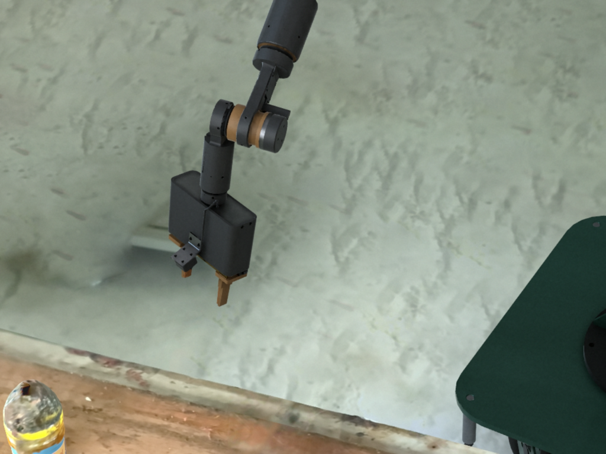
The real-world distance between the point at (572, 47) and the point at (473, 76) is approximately 0.21 meters.
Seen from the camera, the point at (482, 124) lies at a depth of 3.88 meters.
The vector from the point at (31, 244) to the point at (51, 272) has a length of 0.09 meters.
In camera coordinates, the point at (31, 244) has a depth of 3.67 meters.
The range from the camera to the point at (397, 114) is 3.91 meters.
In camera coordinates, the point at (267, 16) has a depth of 2.88 meters.
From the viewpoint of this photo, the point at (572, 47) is 4.05 meters away.
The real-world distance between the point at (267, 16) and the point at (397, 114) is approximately 1.06 meters.
